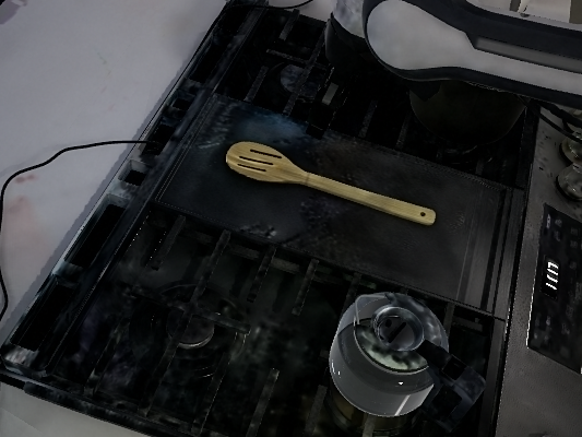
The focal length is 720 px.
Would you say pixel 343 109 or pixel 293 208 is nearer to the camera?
pixel 293 208

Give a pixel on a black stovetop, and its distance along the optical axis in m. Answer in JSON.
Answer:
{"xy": [192, 429], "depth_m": 0.760}

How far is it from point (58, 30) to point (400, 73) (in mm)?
742

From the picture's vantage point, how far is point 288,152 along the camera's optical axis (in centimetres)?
102.3

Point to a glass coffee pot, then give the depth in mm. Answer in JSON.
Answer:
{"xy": [403, 377], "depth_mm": 730}

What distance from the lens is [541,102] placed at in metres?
0.90

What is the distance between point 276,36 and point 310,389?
0.65 meters

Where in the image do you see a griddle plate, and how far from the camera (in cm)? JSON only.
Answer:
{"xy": [353, 243], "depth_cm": 93.8}

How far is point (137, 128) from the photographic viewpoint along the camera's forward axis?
105.5cm

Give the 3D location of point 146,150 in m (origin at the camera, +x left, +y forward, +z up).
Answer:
(0.204, 1.014, 0.096)

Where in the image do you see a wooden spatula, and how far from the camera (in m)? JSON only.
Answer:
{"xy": [245, 158], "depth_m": 1.003}

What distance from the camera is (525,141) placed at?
1090mm

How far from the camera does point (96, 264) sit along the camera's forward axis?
860 millimetres

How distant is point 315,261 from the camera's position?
35.62 inches

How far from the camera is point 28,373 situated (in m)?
0.78

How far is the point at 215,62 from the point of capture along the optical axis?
1.15 meters

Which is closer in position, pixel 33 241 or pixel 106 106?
pixel 33 241

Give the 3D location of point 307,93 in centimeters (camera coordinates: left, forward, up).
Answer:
(-2.6, 114.9, 20.0)

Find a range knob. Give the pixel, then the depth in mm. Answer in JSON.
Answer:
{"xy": [573, 176], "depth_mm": 1059}

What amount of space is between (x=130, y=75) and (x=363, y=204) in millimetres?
429

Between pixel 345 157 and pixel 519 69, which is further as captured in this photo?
pixel 345 157

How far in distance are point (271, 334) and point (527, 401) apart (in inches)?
12.46
